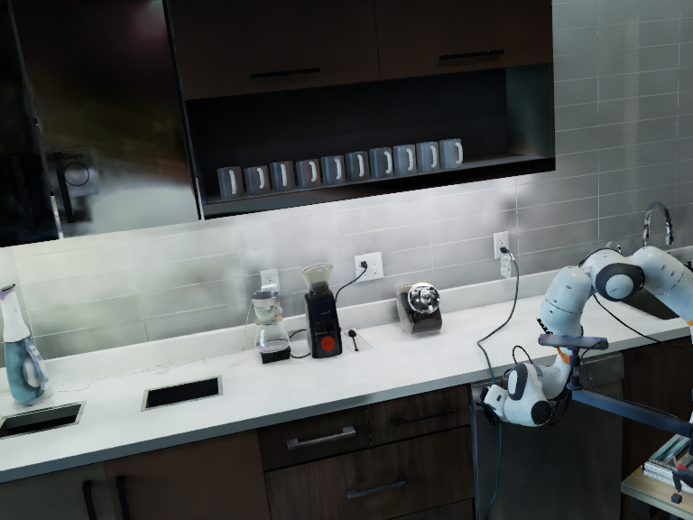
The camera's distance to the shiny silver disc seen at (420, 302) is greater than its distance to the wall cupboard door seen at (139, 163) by 0.47 m.
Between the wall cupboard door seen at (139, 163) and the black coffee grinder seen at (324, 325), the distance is 0.89 m.
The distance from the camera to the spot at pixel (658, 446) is 2.46 m.
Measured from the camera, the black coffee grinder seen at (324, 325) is 2.39 m away.
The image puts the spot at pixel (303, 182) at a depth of 2.23 m.
